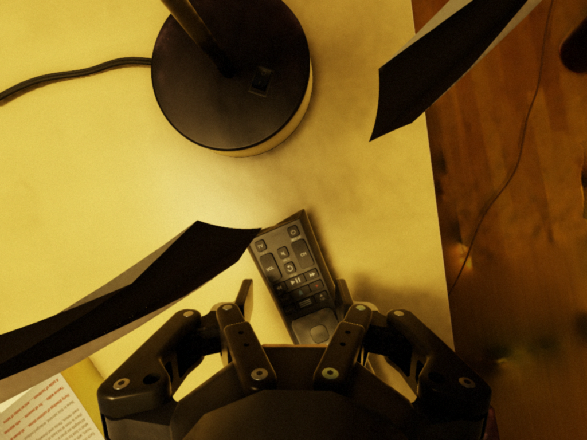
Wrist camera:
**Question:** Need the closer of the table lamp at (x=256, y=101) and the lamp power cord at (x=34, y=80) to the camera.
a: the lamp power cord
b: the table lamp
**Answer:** b: the table lamp

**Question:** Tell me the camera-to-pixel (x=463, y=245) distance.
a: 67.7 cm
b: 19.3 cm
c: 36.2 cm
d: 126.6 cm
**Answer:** d: 126.6 cm

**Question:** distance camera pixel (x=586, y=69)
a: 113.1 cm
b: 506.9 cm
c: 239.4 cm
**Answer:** a: 113.1 cm

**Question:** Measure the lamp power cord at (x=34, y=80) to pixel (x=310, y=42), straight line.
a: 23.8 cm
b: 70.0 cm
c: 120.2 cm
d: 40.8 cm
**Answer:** a: 23.8 cm

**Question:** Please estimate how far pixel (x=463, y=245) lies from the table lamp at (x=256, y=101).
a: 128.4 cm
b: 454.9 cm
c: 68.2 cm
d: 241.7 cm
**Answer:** a: 128.4 cm

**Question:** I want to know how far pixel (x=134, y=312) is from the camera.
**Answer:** 1.9 cm

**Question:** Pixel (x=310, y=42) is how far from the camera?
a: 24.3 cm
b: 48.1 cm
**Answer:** a: 24.3 cm

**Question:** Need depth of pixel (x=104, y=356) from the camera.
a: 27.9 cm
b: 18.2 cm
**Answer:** a: 27.9 cm

